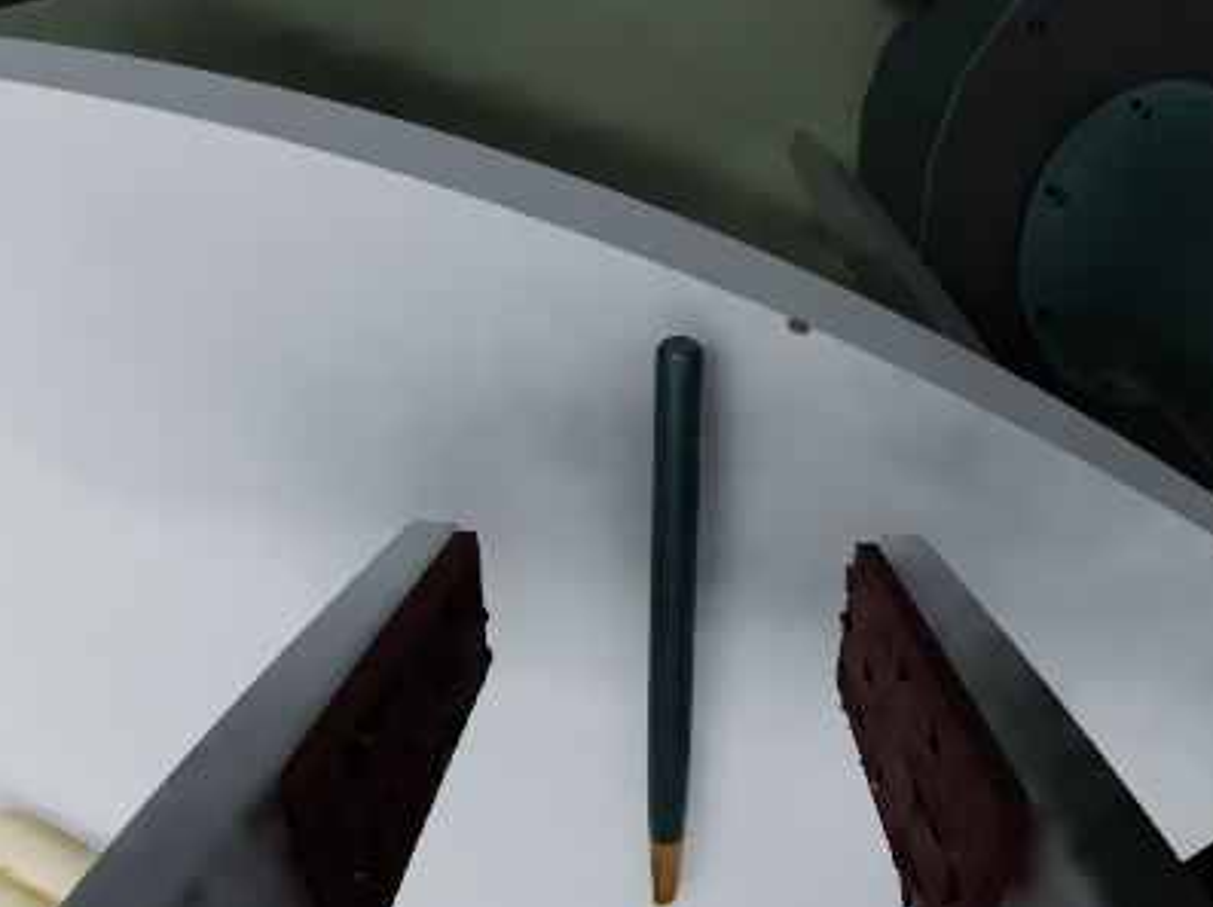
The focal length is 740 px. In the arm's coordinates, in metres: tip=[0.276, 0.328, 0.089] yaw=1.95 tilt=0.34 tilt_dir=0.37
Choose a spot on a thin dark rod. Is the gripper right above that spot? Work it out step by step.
Thin dark rod: at (688, 447)
Where the gripper would land: (668, 521)
Offset right in the image ≈ 0.002 m
Offset up in the image ≈ 0.010 m
Image right, in the arm's axes = (cos(yaw), sin(yaw)) = (cos(1.95), sin(1.95)) = (-0.370, 0.929)
Image up, in the arm's axes = (-sin(yaw), cos(yaw)) = (-0.929, -0.370)
Move = offset right × image right + offset up × image up = 0.002 × (-0.370, 0.929) + 0.010 × (-0.929, -0.370) = (-0.010, -0.002) m
Goal = tip + move = (0.276, 0.328) + (-0.010, -0.002) = (0.266, 0.326) m
Distance to move = √((-0.010)² + (-0.002)²) = 0.010 m
Lined up (within 0.02 m)? 0.010 < 0.02, so yes
